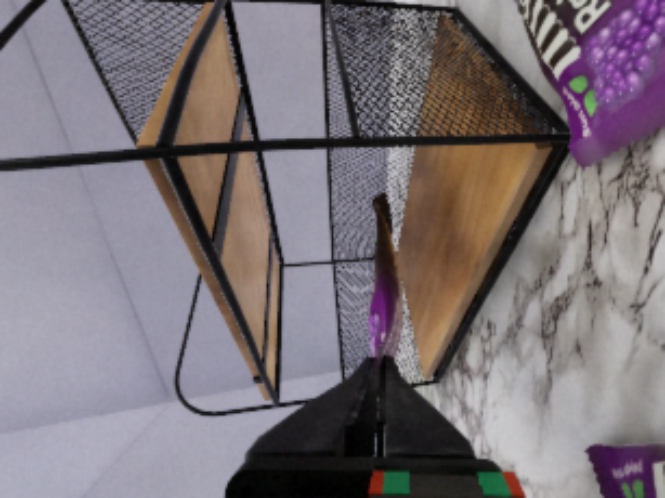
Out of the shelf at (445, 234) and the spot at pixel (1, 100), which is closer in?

shelf at (445, 234)

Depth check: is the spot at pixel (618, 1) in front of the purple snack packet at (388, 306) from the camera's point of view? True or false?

True

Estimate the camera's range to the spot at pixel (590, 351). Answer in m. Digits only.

0.138

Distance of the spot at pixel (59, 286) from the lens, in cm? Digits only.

62.0

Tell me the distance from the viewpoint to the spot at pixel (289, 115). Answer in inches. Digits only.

19.3

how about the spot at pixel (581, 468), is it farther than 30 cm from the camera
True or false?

False

